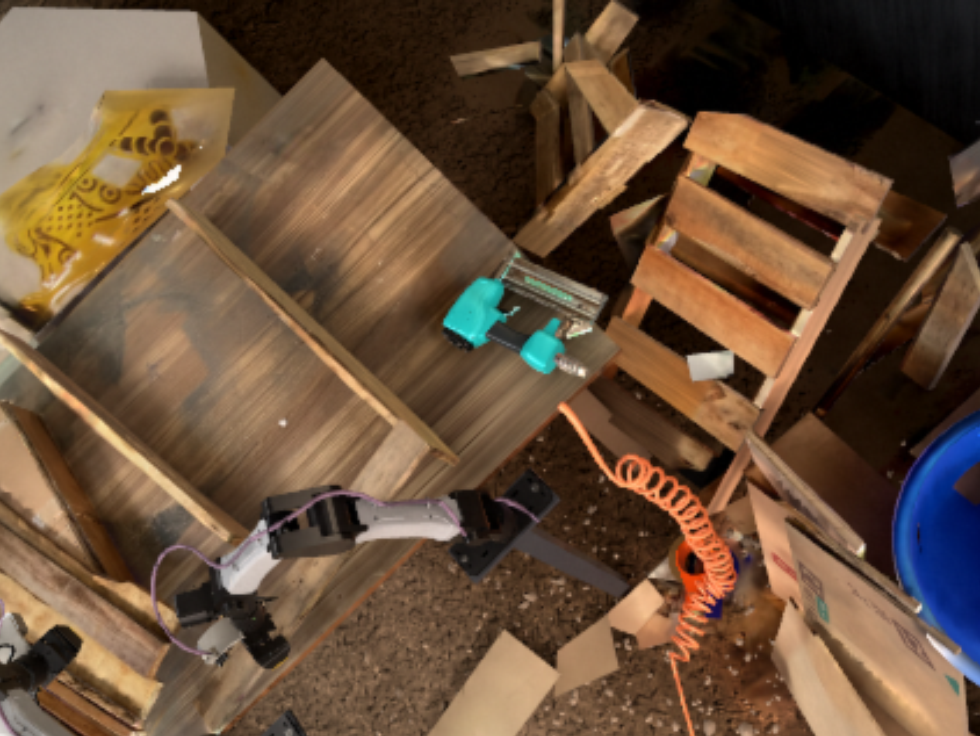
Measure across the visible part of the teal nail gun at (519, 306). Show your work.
Actual size ~ 24.8 cm
Endpoints: (463, 292), (591, 326)
Apparent size = sqrt((591 - 463)**2 + (326 - 292)**2) = 132 px
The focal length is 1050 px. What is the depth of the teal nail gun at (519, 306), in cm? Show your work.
Depth = focal length * actual size / apparent size = 1050 * 24.8 / 132 = 197.3 cm
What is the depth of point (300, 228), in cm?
224.3
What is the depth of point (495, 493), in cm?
270.5
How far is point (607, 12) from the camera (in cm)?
229.1
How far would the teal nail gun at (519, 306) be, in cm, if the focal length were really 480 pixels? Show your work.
Depth = focal length * actual size / apparent size = 480 * 24.8 / 132 = 90.2 cm
